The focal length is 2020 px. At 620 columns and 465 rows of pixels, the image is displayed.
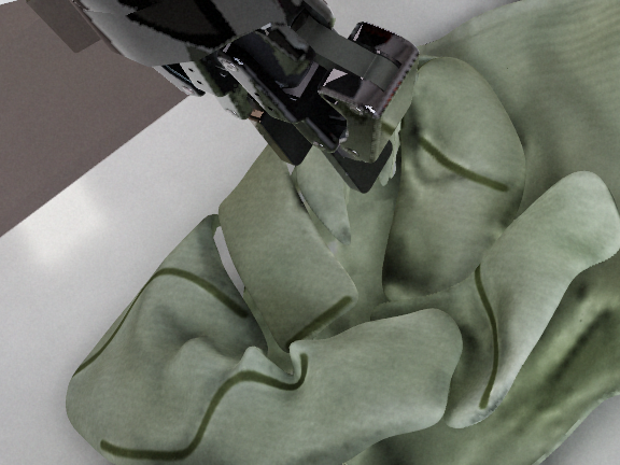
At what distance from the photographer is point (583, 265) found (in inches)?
29.44

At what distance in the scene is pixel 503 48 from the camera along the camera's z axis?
84.7 cm

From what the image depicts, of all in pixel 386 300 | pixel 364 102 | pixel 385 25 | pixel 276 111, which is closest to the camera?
pixel 364 102

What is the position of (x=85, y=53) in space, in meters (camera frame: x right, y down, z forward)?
(-0.225, -0.179, 2.019)

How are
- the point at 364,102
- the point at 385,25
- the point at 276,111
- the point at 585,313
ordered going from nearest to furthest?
the point at 364,102
the point at 276,111
the point at 585,313
the point at 385,25

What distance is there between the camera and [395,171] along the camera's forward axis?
0.842 m

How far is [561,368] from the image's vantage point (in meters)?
0.763

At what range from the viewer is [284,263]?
0.781 meters

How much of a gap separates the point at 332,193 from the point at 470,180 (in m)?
0.056

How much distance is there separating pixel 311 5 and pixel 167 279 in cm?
20.5

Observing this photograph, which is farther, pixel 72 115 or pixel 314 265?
pixel 72 115

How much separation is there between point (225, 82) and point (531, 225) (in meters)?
0.135

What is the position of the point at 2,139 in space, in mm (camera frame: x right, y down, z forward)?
(-307, -93, 2013)

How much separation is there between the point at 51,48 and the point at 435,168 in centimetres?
127.8

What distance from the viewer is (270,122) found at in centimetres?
73.0

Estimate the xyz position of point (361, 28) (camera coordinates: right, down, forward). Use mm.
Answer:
(16, -65, 647)

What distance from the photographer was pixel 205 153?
2.962 ft

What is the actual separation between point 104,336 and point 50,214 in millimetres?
94

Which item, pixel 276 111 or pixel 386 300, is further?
pixel 386 300

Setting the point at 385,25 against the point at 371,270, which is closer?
the point at 371,270

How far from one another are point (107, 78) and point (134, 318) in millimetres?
1192

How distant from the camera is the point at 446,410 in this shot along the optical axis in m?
0.732

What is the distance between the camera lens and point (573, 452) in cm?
76.0
